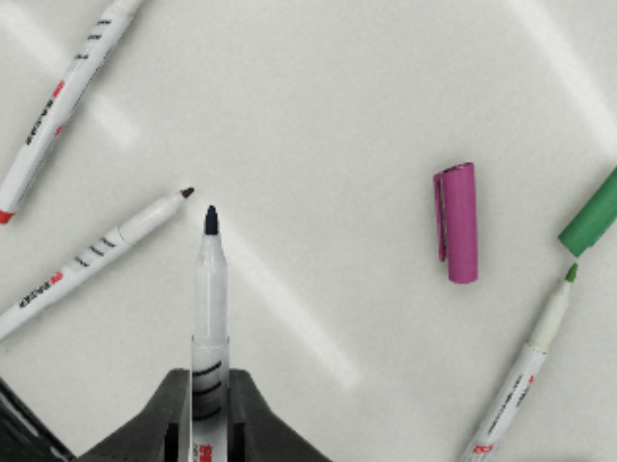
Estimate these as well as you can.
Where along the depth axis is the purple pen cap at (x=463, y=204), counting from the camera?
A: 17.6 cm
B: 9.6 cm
A
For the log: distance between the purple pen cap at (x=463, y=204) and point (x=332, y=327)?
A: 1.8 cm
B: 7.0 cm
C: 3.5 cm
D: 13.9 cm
B
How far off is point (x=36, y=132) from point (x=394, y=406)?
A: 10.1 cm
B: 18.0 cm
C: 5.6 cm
B
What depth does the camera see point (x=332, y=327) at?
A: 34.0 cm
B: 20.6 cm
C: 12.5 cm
B
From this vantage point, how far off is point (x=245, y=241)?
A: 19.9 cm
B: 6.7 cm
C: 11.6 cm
A
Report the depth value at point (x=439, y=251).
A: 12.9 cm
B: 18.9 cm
B
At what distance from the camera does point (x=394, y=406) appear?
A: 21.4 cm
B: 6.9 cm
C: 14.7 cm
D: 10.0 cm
A
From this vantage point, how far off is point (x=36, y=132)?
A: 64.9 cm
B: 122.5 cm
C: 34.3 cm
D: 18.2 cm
D
